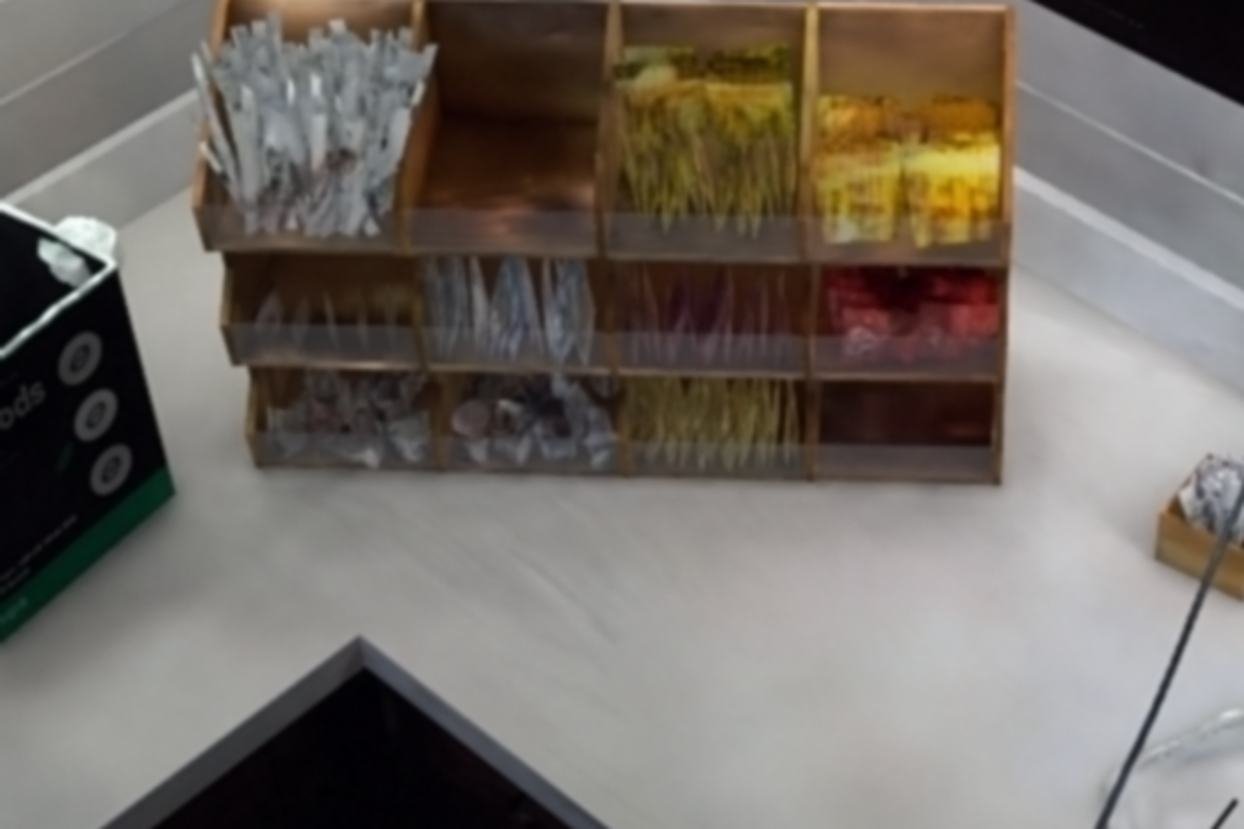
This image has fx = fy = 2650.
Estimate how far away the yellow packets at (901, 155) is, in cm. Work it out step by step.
Real span ≈ 15.1 cm
Edges: (815, 155), (1001, 155)
Span in pixels = 1001 - 815 = 186 px
Distance = focal length · real span / span in pixels = 2650 · 15.1 / 186 = 215.1 cm
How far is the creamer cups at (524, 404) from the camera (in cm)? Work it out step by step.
Real span ≈ 11.9 cm
Edges: (463, 403), (595, 407)
Span in pixels = √((595 - 463)² + (407 - 403)²) = 132 px
Distance = focal length · real span / span in pixels = 2650 · 11.9 / 132 = 238.9 cm
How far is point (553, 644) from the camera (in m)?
2.245
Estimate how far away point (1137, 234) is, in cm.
248.5
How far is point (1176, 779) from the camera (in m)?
2.139
